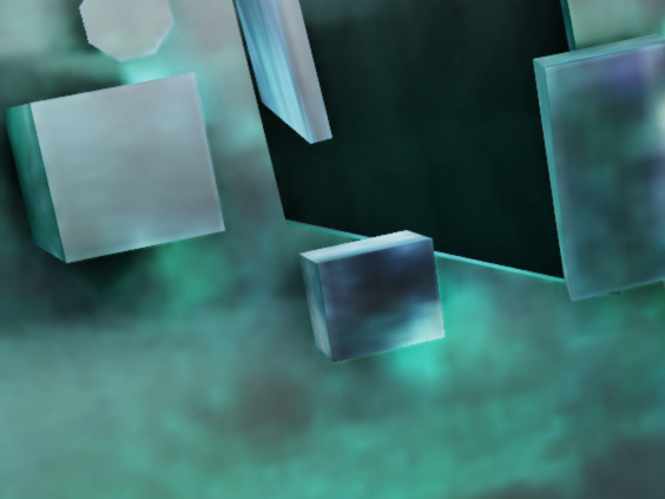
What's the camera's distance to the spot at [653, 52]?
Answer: 3.5 inches
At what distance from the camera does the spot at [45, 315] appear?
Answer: 3.6 inches
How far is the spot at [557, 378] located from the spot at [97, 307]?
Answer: 1.3 inches
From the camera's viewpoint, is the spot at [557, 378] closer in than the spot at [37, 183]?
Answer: No
